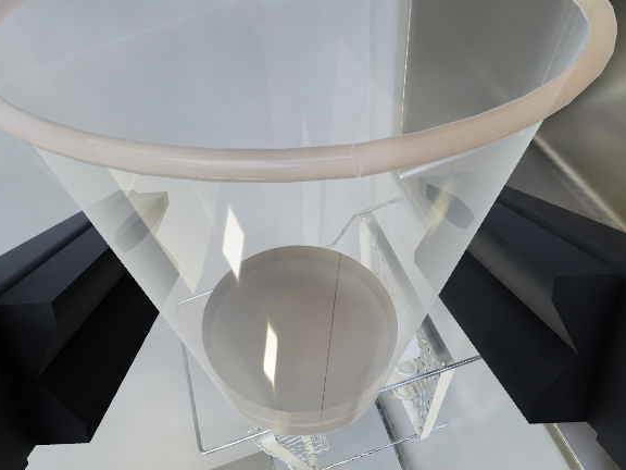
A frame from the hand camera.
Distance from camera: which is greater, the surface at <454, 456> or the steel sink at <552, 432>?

the surface at <454, 456>

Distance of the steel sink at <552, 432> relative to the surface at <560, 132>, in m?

0.322 metres

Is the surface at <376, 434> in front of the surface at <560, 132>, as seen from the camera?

no

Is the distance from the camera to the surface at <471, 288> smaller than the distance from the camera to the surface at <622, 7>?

yes

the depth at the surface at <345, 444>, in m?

1.735 metres

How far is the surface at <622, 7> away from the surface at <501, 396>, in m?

0.393 metres

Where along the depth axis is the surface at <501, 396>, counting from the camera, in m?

0.492 metres

